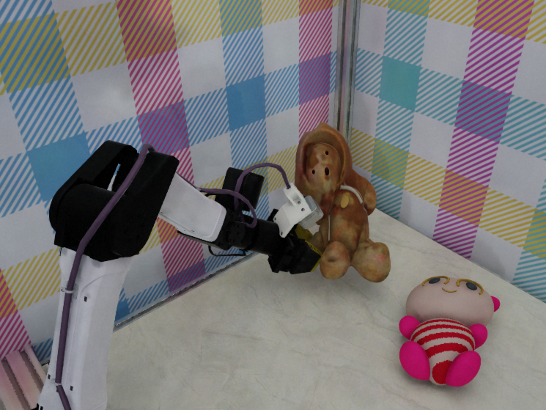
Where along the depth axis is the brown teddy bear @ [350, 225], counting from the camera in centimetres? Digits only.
88.2
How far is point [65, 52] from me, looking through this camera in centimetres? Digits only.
71.3
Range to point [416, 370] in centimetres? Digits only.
77.6
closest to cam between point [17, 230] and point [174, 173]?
point [174, 173]
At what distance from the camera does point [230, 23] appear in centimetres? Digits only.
86.8
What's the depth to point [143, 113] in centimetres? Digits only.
83.3
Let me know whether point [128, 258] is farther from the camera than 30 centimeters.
Yes
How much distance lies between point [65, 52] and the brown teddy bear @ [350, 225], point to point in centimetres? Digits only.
51.2
